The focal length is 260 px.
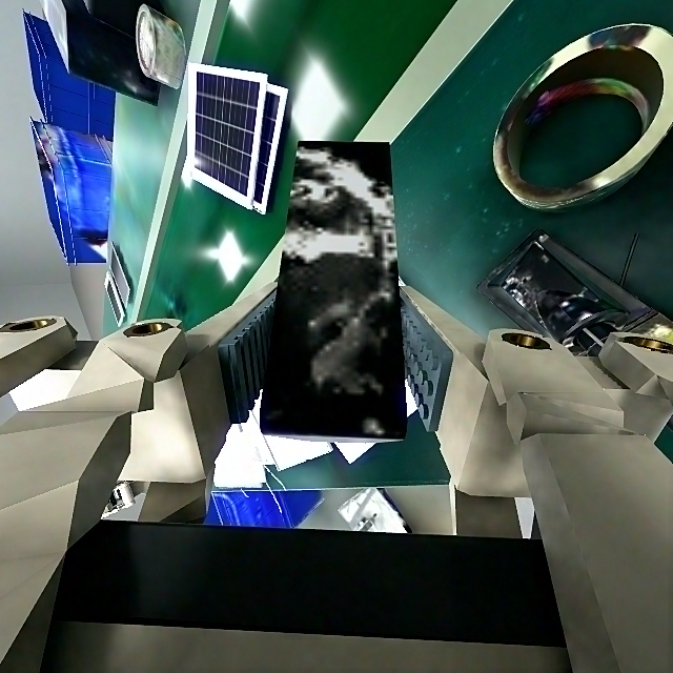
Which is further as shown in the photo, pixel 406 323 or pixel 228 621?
pixel 406 323

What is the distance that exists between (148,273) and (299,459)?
0.934 meters

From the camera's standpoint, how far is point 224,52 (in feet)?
1.616

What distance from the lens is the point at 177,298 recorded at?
91.9 centimetres

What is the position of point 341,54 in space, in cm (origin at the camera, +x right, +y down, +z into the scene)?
(0.6, -37.2, 34.6)

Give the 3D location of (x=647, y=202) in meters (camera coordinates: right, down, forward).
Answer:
(0.232, -0.100, 0.196)

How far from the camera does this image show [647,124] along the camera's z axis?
17.6 cm

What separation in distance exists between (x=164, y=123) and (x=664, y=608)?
96.4 centimetres

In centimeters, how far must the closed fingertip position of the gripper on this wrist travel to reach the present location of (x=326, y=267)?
2.2

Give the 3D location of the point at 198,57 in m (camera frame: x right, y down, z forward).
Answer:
(-0.270, -0.546, 0.514)

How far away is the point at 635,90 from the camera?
17.8 cm

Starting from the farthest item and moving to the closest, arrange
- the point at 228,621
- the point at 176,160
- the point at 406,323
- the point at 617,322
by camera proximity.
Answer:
1. the point at 176,160
2. the point at 617,322
3. the point at 406,323
4. the point at 228,621

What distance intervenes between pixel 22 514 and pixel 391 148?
0.384 metres

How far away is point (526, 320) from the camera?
0.793 ft

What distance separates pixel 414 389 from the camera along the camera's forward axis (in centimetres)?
6.3

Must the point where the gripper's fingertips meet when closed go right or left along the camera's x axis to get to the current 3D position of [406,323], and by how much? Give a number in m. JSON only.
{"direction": "right", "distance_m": 0.018}

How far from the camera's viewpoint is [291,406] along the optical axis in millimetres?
68

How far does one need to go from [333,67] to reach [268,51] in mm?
157

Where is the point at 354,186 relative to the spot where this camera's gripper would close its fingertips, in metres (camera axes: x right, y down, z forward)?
(0.006, -0.046, -0.003)

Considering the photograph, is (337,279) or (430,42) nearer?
(337,279)

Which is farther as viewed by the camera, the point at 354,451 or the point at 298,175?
the point at 354,451

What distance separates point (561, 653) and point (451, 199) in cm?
33.2

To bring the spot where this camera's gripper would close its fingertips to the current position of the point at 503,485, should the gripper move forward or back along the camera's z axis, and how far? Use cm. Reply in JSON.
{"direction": "back", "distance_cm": 5.9}

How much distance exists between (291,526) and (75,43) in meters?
2.121

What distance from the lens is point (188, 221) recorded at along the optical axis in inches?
28.99

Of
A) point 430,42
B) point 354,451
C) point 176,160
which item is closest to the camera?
point 430,42

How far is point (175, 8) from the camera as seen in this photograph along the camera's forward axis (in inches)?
20.93
